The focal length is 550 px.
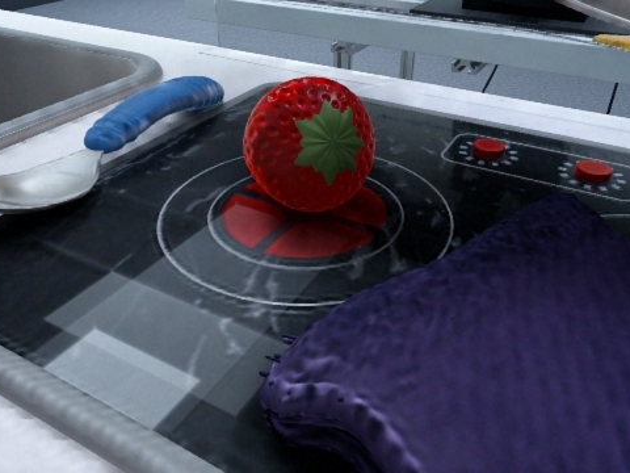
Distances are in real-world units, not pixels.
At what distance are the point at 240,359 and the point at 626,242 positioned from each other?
3.78 inches

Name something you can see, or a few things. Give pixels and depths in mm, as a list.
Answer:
- strawberry (301, 164): 153 mm
- blue handled spoon (82, 176): 186 mm

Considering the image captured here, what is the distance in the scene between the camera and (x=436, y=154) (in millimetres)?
209

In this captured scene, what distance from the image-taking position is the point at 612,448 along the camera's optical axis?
0.285 ft

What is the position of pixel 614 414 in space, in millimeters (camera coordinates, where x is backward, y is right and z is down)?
(-92, 50, 30)

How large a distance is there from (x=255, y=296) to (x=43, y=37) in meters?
0.29

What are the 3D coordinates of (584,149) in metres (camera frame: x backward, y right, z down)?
(-0.213, 0.104, -0.034)

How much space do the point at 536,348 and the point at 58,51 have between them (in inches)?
12.97

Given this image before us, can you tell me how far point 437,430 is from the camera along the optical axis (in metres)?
0.09

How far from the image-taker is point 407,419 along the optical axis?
0.298ft

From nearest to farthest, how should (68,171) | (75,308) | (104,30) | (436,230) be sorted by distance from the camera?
(75,308) → (436,230) → (68,171) → (104,30)

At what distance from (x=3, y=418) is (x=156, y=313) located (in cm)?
3.8

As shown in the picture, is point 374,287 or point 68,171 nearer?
point 374,287

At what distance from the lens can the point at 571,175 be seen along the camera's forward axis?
0.638ft

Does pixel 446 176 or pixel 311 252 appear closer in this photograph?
pixel 311 252

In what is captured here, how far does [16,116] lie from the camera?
1.255ft

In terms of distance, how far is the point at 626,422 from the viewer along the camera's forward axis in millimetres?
91

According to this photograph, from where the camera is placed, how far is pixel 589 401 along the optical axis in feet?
0.31
